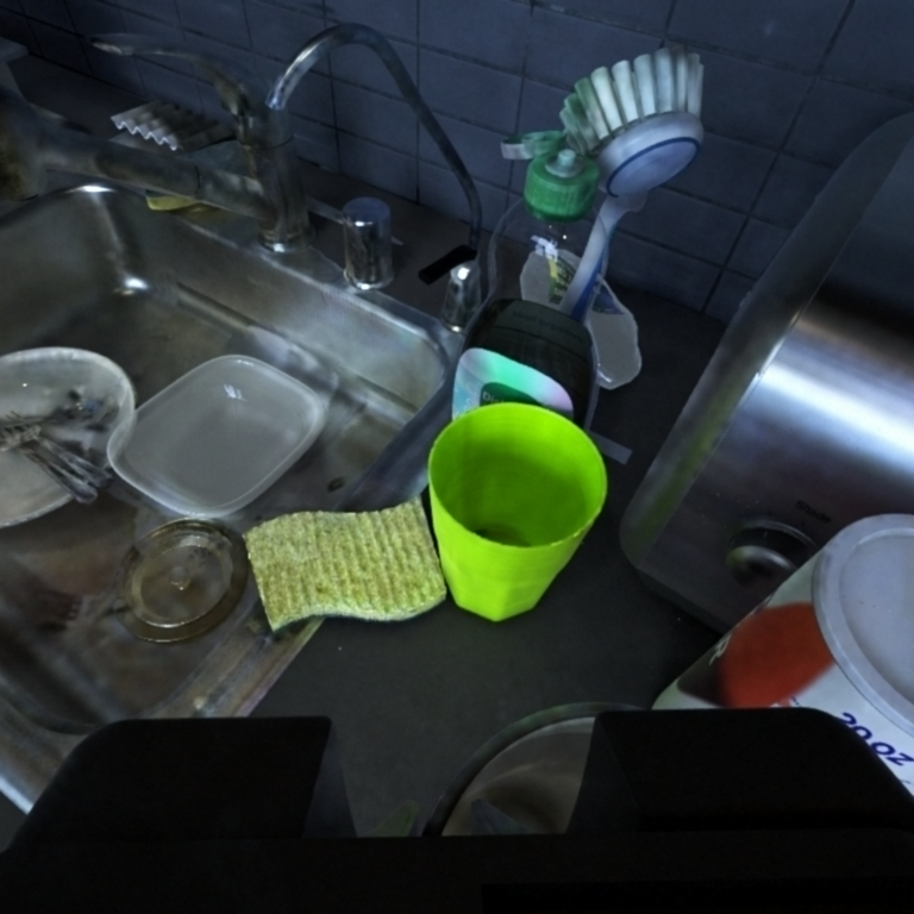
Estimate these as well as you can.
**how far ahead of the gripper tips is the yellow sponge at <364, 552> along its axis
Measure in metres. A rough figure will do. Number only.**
0.22

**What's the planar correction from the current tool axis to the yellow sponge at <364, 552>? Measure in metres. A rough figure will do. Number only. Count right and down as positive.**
[-0.04, 0.05]

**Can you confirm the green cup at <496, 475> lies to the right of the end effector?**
yep

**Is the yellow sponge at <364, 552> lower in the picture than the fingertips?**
nope

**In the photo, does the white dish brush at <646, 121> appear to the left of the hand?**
nope

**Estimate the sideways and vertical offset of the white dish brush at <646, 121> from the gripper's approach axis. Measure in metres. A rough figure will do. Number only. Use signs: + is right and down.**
[0.09, -0.17]

